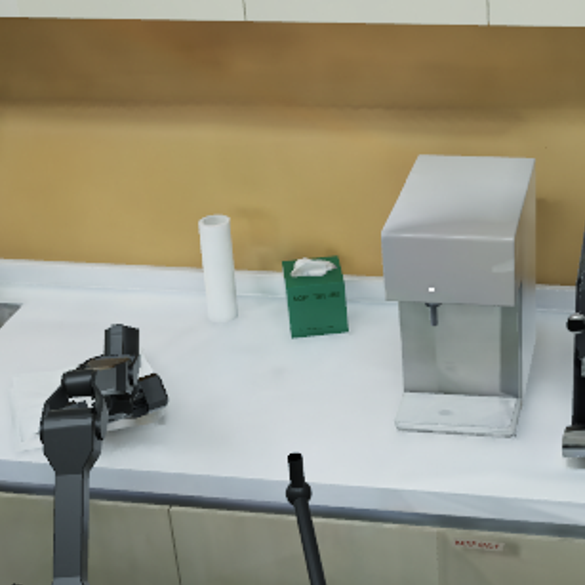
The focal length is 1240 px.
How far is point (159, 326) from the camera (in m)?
2.499
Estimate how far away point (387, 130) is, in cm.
241.2
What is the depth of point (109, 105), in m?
2.482
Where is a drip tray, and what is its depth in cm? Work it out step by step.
Location: (452, 412)
Edge pixels: (398, 406), (514, 412)
Apparent size = sqrt((514 - 398)**2 + (412 - 406)**2) = 116 px
Actual size ~ 20.4 cm
Depth = focal length * actual size / apparent size = 1240 * 20.4 / 116 = 218.1 cm
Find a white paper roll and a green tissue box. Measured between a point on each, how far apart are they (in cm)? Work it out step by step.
White paper roll: at (221, 282), depth ~ 246.6 cm
Green tissue box: at (307, 288), depth ~ 239.9 cm
Gap in the image plane ~ 17.9 cm
Depth gap = 246.6 - 239.9 = 6.7 cm
Straight-line distance = sqrt(gap in the image plane**2 + depth gap**2) = sqrt(17.9**2 + 6.7**2) = 19.1 cm
